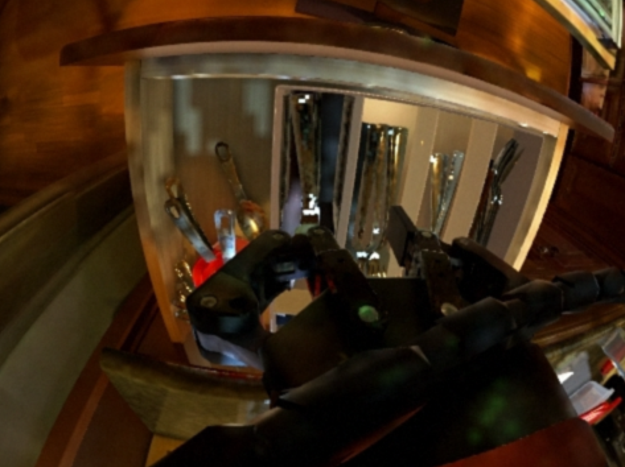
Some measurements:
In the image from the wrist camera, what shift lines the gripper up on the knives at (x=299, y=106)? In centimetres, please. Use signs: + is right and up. [-4.2, 6.4]
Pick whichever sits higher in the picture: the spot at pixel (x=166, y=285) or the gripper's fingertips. The gripper's fingertips
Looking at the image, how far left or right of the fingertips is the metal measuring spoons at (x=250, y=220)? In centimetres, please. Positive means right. -10.1
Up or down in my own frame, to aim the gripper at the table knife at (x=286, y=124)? up
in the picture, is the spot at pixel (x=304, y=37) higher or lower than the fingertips Higher
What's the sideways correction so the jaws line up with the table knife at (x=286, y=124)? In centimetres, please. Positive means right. -5.5
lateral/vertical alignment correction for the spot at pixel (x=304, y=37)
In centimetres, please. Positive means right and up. [-3.4, 10.9]
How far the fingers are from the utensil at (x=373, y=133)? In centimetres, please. 12.6
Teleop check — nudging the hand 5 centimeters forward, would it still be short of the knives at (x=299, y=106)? Yes
